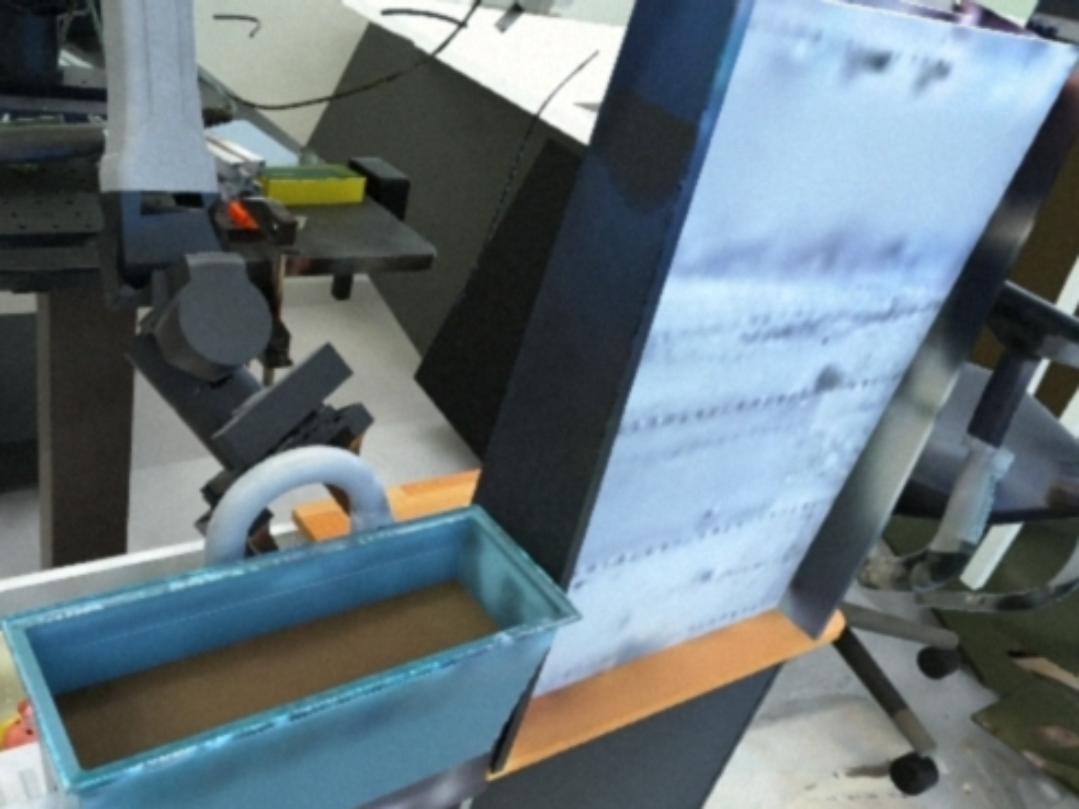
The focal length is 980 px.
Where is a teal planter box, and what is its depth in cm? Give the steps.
Location: (393, 685)
Edge pixels: (41, 769), (582, 617)
Span in pixels = √((582 − 41)² + (769 − 617)²) = 562 px
Real span ≈ 25.9 cm
Depth = focal length × real span / span in pixels = 980 × 25.9 / 562 = 45.2 cm
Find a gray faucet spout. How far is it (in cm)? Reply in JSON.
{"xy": [275, 479], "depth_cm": 48.1}
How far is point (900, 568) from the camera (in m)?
1.240
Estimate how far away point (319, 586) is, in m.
0.517
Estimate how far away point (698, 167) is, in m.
0.433
